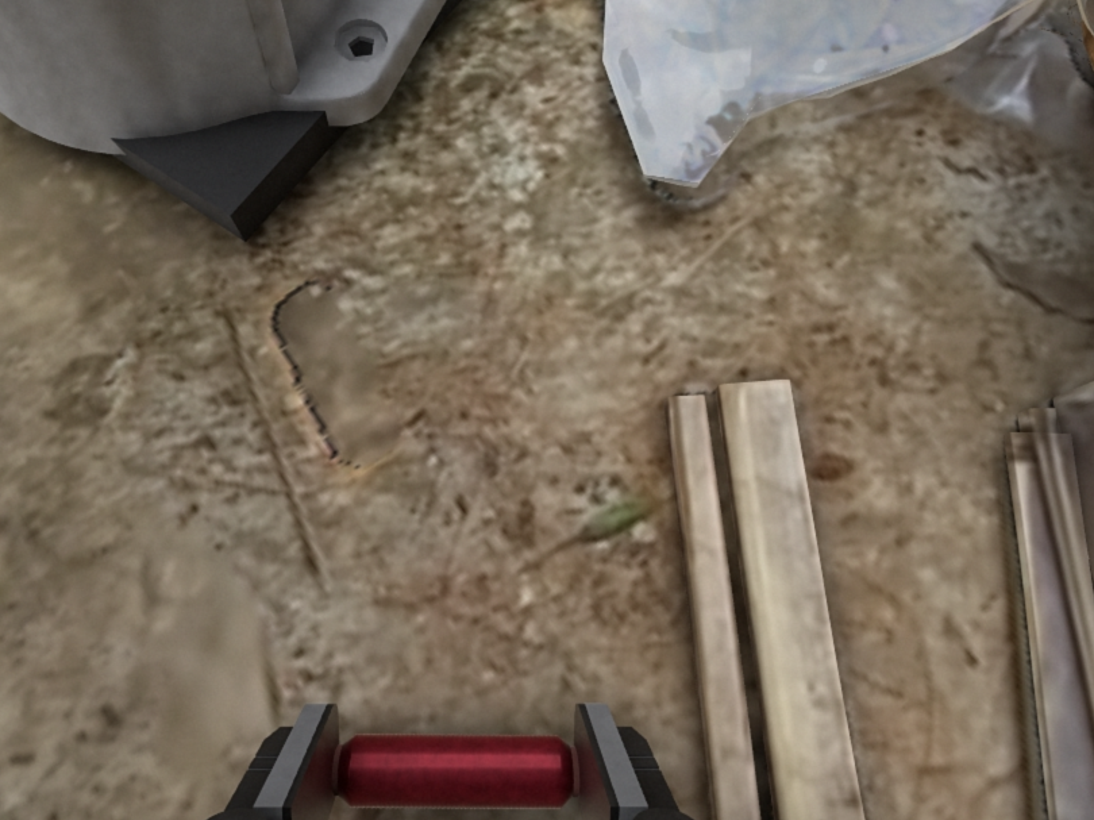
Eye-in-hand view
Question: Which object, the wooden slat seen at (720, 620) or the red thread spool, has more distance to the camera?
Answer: the wooden slat

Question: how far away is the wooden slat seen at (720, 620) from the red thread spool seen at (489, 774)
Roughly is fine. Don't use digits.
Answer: seven centimetres

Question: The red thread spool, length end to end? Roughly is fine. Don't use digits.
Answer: six centimetres

